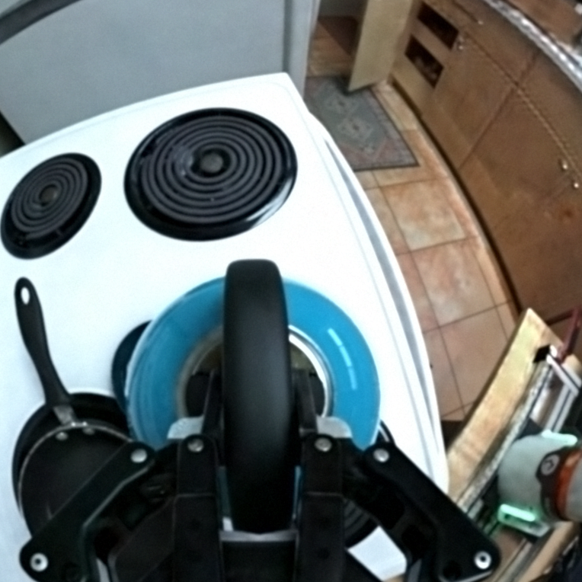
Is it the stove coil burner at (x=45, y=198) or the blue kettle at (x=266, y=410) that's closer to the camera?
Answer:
The blue kettle.
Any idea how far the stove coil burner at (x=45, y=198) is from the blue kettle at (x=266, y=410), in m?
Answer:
0.478 m.
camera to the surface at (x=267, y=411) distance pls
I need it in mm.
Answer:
116 mm.
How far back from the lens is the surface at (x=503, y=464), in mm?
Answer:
445 mm.
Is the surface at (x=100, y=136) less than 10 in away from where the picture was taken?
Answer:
No.
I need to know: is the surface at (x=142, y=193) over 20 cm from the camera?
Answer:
Yes.
